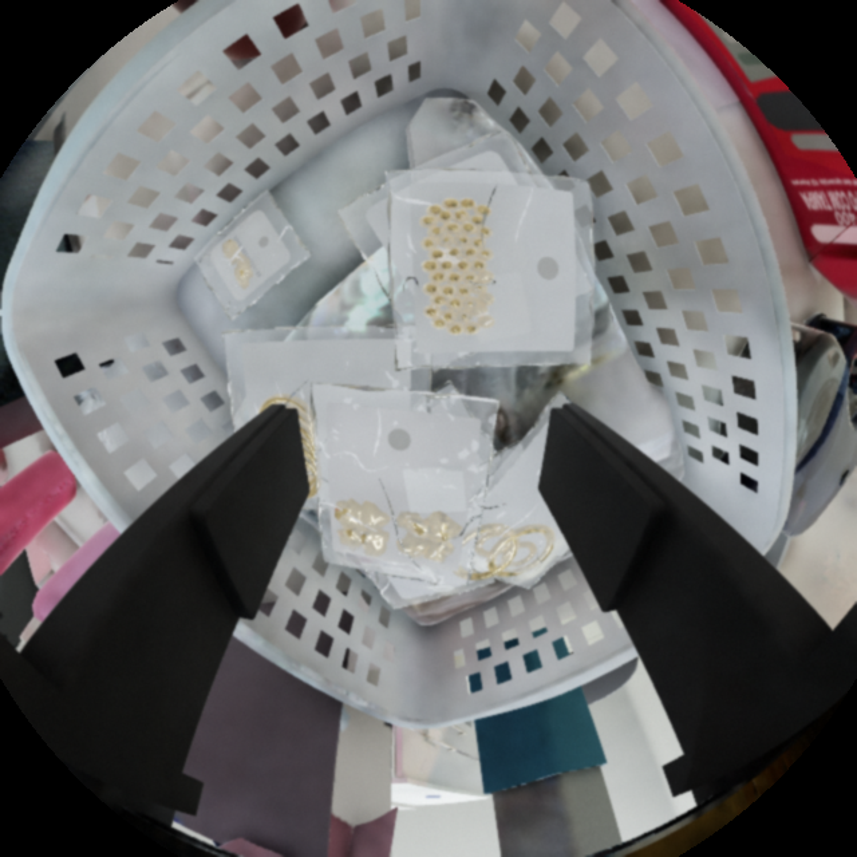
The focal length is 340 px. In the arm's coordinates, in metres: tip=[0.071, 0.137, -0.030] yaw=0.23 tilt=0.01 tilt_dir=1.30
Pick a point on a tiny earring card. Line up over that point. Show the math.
Tiny earring card: pixel (247, 251)
Going straight down, the gripper lands at: (423, 421)
Error right in the image ~ -0.065 m
Error up in the image ~ 0.056 m
Image right, in the arm's axes = (cos(yaw), sin(yaw)) = (cos(0.23), sin(0.23)) = (0.974, 0.228)
Image up, in the arm's axes = (-sin(yaw), cos(yaw)) = (-0.228, 0.974)
Move = error right * image right + error up * image up = -0.065 * (0.974, 0.228) + 0.056 * (-0.228, 0.974) = (-0.076, 0.040) m
New position = tip + move = (0.071, 0.137) + (-0.076, 0.040) = (-0.005, 0.177) m
Length of the move = sqrt((-0.076)**2 + 0.040**2) = 0.086 m
Lined up to begin with (within 0.02 m)? 0.086 >= 0.02, so no
